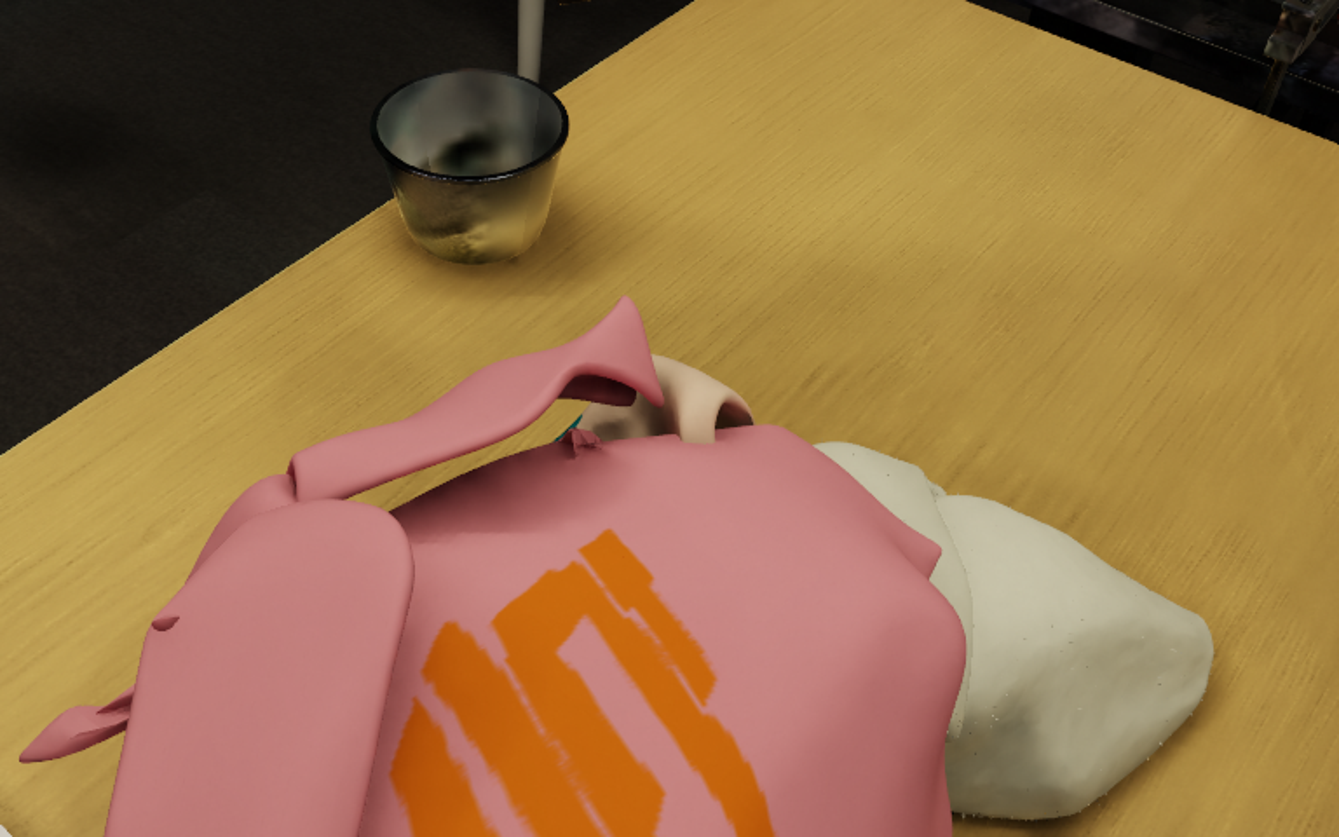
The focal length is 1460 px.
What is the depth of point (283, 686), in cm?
27.8
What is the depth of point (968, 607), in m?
0.41
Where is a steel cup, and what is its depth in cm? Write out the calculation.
Pixel: (475, 143)
Endpoints: (435, 256), (484, 69)
Apparent size = √((484 - 435)² + (256 - 69)²) = 193 px
True size ≈ 8.4 cm
Distance = focal length × true size / apparent size = 1460 × 8.4 / 193 = 63.5 cm
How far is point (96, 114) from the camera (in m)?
1.93
